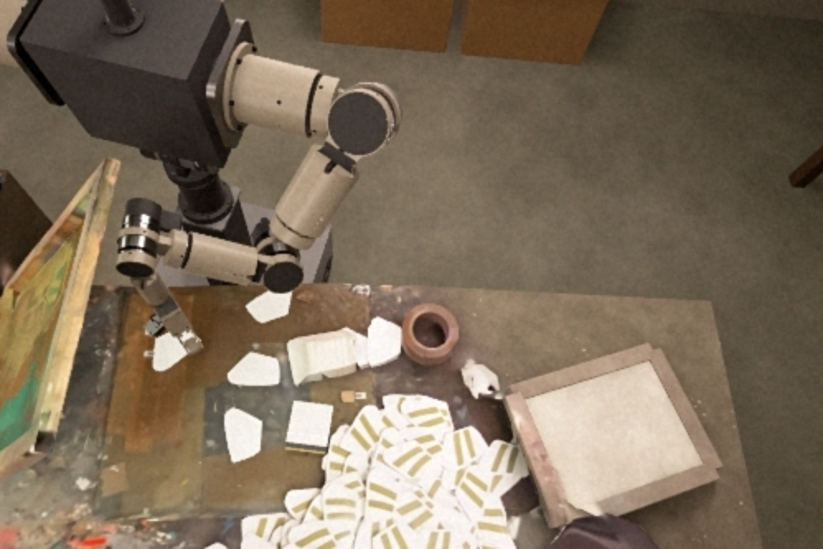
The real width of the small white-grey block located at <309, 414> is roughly 3.2 in.
